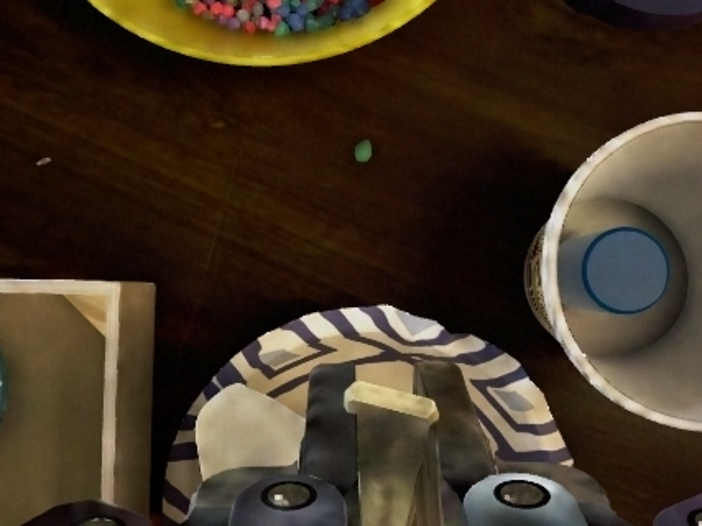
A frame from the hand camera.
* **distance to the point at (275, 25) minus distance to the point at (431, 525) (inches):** 9
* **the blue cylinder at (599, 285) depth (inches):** 13
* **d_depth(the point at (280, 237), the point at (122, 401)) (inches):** 2
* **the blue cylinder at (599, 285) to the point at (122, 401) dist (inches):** 6
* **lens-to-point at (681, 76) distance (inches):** 15
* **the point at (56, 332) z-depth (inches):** 15
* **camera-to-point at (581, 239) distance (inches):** 14
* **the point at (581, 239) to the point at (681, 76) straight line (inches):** 4
